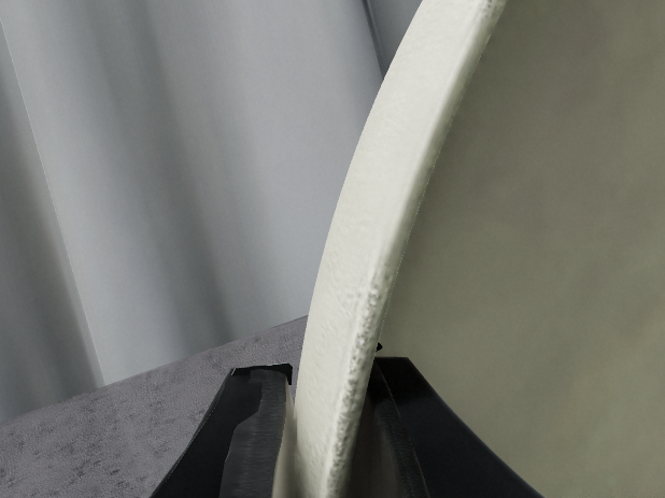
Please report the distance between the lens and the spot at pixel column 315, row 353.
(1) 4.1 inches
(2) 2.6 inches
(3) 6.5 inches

1

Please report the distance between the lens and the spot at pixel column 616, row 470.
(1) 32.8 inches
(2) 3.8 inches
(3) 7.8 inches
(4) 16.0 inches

3

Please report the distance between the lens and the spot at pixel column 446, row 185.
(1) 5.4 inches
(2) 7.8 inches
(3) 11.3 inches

1

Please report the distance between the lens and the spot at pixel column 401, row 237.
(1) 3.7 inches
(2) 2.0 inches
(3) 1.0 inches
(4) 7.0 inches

1

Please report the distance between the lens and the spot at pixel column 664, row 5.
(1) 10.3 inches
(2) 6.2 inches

2

